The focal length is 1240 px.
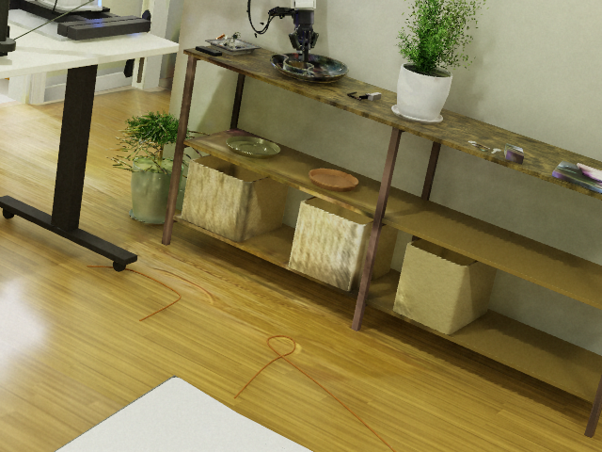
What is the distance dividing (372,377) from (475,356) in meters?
0.47

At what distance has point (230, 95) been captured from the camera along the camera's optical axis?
4.82 m

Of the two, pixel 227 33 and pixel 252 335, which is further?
pixel 227 33

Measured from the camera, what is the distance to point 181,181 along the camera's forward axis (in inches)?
191.99

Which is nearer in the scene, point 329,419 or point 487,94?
point 329,419

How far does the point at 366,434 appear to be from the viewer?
11.979ft

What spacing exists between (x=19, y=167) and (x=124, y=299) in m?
1.27

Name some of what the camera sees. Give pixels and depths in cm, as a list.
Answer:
- round divided tray (326,71): 446.1 cm
- small boxy block (515,151): 385.5 cm
- potted plant (415,98): 404.4 cm
- shallow round dish (256,144): 464.5 cm
- clay saucer (330,176): 444.8 cm

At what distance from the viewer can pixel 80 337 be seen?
3.90 metres

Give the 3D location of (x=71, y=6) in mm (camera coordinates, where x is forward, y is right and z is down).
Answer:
(4086, -755, -721)

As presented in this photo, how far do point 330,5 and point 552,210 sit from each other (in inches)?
43.07

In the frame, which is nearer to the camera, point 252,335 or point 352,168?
point 252,335

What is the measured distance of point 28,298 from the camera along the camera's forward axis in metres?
4.09

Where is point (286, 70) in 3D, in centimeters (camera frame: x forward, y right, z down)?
(427.8, -5.0, -53.5)

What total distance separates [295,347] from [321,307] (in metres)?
0.37

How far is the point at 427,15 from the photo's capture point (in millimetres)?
4014

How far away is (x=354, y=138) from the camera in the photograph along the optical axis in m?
4.55

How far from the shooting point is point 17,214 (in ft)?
15.11
